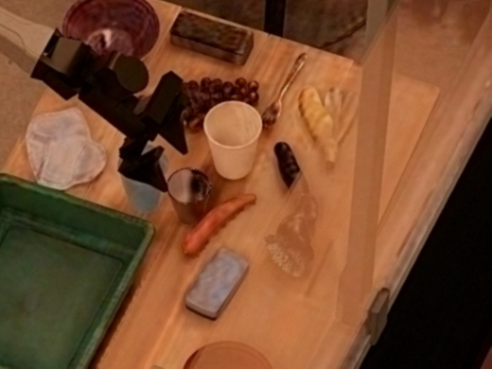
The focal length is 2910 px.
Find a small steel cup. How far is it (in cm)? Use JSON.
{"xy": [181, 183], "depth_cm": 455.3}
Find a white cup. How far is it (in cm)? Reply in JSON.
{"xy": [230, 154], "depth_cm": 453.9}
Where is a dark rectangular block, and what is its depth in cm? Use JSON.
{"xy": [188, 24], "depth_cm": 476.2}
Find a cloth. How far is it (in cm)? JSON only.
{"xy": [74, 154], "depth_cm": 464.7}
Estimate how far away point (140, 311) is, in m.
4.477
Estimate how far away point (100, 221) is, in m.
4.519
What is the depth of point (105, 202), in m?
4.600
